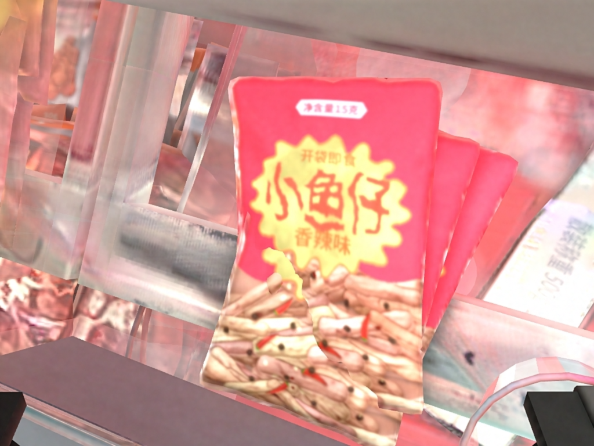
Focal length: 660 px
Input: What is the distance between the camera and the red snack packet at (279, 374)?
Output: 24.3 cm
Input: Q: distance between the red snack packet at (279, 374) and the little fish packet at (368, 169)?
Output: 8.3 cm
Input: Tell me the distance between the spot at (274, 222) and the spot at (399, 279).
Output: 5.0 cm
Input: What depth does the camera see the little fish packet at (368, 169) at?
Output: 22.6 cm
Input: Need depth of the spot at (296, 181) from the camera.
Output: 23.5 cm
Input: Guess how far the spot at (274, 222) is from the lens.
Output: 24.0 cm
